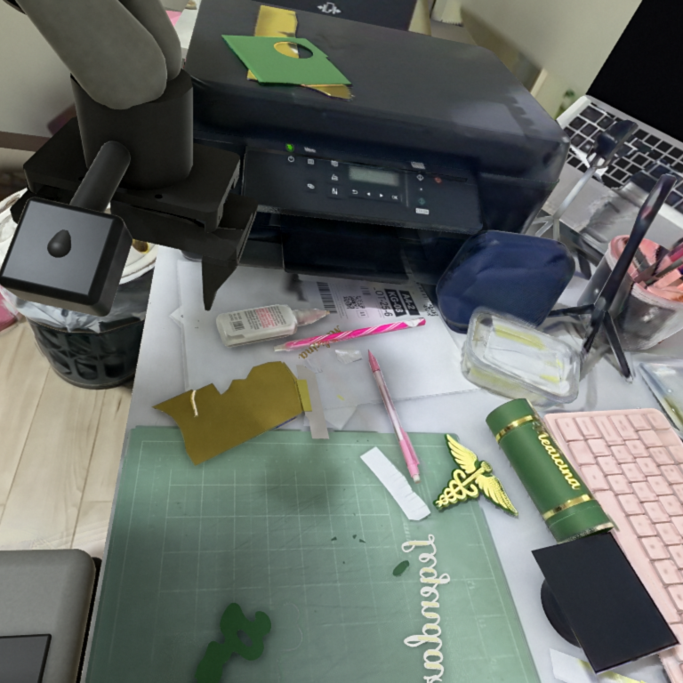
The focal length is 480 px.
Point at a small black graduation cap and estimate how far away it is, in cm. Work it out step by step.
Location: (574, 595)
Endpoints: (555, 629), (638, 577)
Apparent size = √((638 − 555)² + (629 − 577)²) = 98 px
Real size ≈ 7.4 cm
Depth = focal length × real size / apparent size = 480 × 7.4 / 98 = 36.2 cm
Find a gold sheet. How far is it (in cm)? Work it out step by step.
Location: (203, 432)
Endpoints: (181, 432), (294, 382)
Apparent size = √((294 − 181)² + (432 − 382)²) = 124 px
Real size ≈ 11.6 cm
Depth = focal length × real size / apparent size = 480 × 11.6 / 124 = 44.9 cm
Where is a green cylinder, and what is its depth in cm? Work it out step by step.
Location: (514, 429)
Endpoints: (524, 487), (569, 458)
Apparent size = √((569 − 524)² + (487 − 458)²) = 54 px
Real size ≈ 4.5 cm
Depth = focal length × real size / apparent size = 480 × 4.5 / 54 = 40.0 cm
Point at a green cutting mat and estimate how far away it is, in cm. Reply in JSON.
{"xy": [175, 582], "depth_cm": 33.3}
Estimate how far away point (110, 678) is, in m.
0.293
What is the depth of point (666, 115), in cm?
69.9
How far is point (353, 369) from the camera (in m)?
0.491
